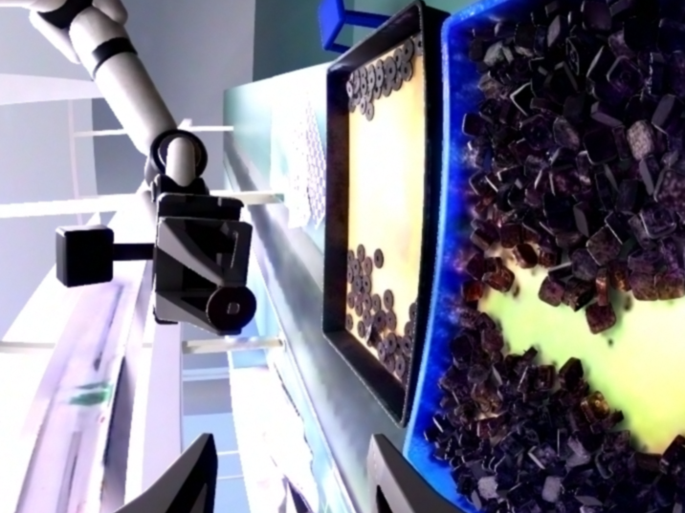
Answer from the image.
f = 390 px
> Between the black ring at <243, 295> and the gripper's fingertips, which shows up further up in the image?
the black ring at <243, 295>
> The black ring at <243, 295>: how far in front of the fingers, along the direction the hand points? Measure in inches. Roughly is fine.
5 in
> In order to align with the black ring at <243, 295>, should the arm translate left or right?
left
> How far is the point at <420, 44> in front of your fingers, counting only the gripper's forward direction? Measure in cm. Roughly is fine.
38 cm
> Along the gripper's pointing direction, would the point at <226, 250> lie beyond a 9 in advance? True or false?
false
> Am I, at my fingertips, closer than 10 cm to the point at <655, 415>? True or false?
false
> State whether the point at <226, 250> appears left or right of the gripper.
left
